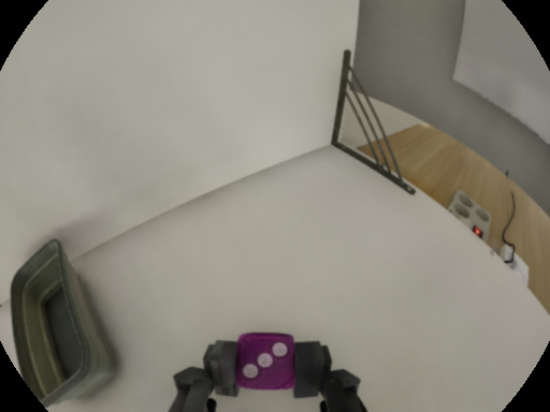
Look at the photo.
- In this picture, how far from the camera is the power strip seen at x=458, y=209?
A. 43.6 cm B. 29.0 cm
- B
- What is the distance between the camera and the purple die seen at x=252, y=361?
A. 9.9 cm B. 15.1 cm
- A
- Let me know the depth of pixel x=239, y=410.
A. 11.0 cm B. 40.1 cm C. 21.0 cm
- A
